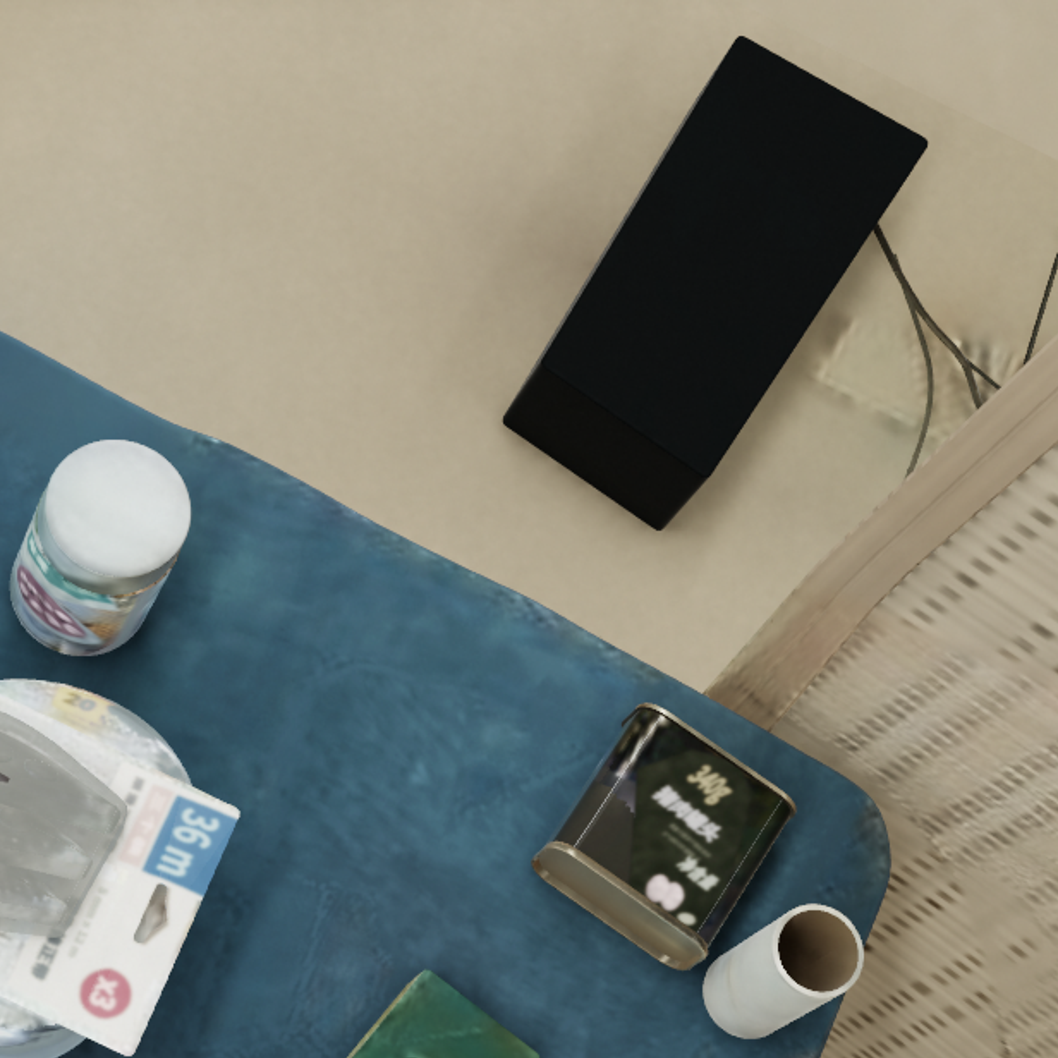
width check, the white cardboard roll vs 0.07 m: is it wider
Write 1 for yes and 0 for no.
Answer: 0
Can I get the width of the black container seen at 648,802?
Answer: Approx. 0.09 m.
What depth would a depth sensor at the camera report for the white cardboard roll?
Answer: Approx. 1.48 m.
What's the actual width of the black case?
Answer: Approx. 0.17 m.
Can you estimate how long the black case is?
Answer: Approx. 0.37 m.
